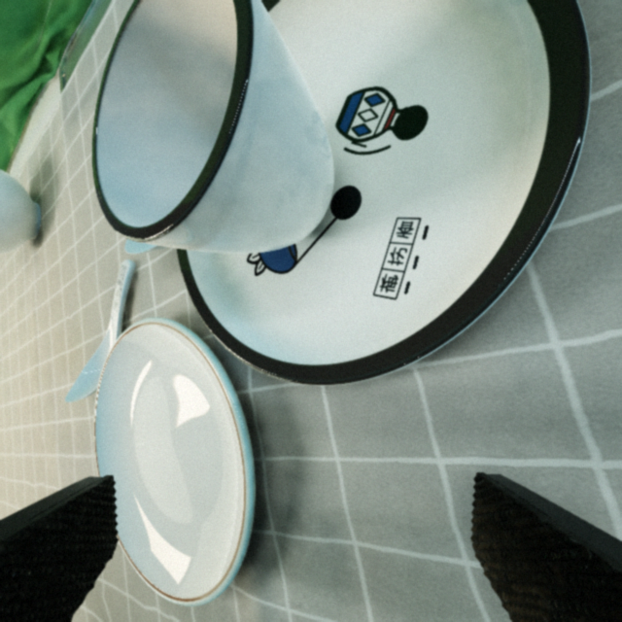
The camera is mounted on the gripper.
The white cup is on the left or the right of the end effector?
Answer:
Left.
What vertical offset, in the gripper frame, lies between the white cup and the gripper's approach axis?
Answer:
0.128 meters up.
how far ahead along the gripper direction is the point at (342, 296)
Answer:
About 0.061 meters.
the move, not forward, that aims the claw at the point at (342, 296)?
Answer:
0.019 meters to the right, 0.054 meters up.
